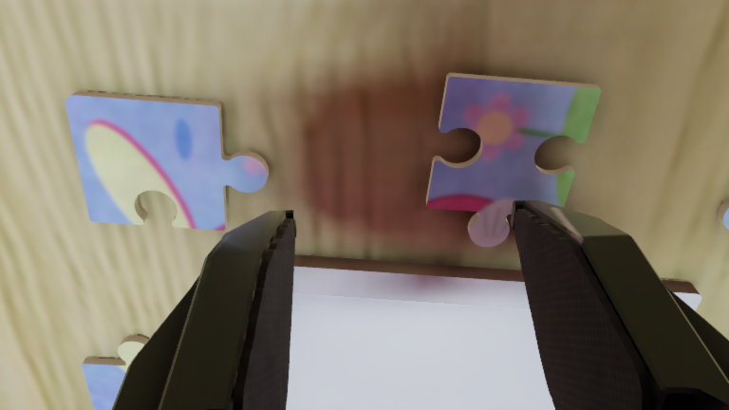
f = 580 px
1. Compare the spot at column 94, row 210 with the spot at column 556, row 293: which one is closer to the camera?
spot at column 556, row 293
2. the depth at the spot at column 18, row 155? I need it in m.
0.123
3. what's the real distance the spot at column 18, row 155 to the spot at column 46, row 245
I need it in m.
0.024
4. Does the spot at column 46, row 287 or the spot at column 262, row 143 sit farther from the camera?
spot at column 46, row 287
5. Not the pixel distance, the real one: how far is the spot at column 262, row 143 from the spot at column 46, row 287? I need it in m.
0.070
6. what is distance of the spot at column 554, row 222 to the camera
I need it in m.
0.088
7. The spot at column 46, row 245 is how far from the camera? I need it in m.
0.136
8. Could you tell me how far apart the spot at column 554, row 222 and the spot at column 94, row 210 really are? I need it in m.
0.097
